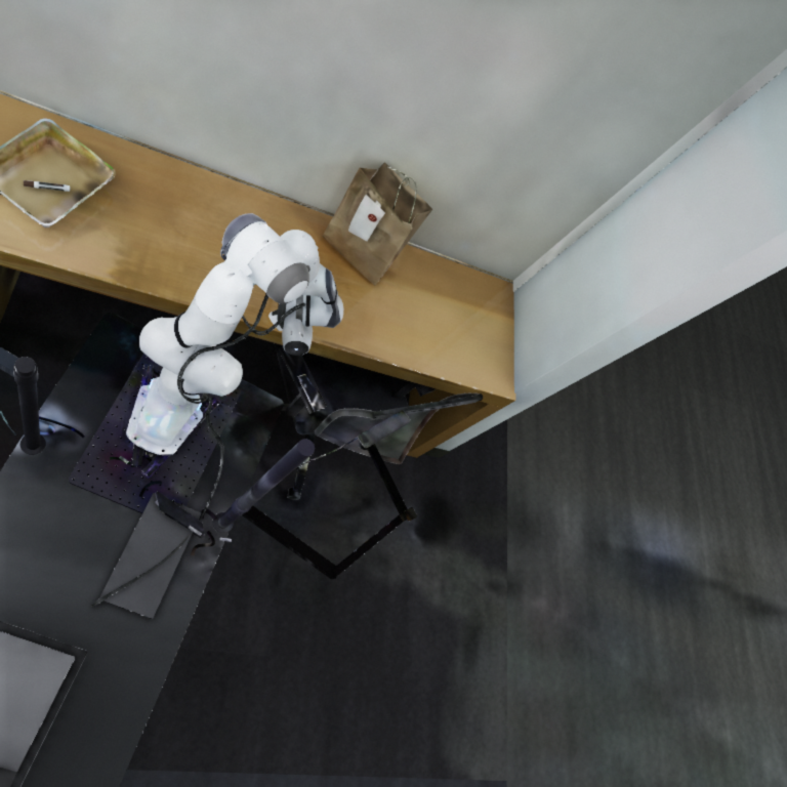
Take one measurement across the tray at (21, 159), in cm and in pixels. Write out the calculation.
Real size ≈ 27.2 cm
Opposite edges: (19, 208), (75, 138)
Size in the image = sqrt((75 - 19)^2 + (208 - 138)^2) = 90 px
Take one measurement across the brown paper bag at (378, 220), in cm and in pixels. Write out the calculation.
Real size ≈ 26.4 cm
Opposite edges: (344, 194), (407, 242)
Size in the image = sqrt((407 - 344)^2 + (242 - 194)^2) = 79 px
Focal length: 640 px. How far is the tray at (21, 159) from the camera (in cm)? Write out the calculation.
Distance = focal length * real size / size in the image = 640 * 27.2 / 90 = 193.4 cm
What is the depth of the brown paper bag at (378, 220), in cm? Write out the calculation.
Distance = focal length * real size / size in the image = 640 * 26.4 / 79 = 213.9 cm
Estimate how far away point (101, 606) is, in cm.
161.2
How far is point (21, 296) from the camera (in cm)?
251.6
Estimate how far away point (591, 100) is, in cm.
179.8
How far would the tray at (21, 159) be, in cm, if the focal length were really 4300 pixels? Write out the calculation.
Distance = focal length * real size / size in the image = 4300 * 27.2 / 90 = 1299.6 cm
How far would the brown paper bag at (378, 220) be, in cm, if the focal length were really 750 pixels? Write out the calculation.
Distance = focal length * real size / size in the image = 750 * 26.4 / 79 = 250.6 cm
